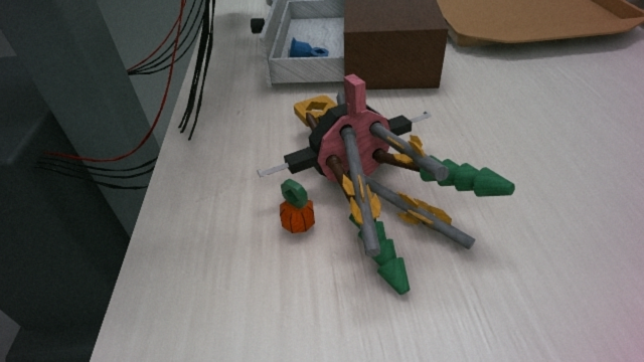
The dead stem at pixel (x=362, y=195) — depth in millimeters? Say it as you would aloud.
two hundred ninety-five millimetres
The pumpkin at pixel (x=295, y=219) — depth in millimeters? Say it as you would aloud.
three hundred forty-five millimetres
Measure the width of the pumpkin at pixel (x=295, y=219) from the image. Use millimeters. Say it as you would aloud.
thirty millimetres
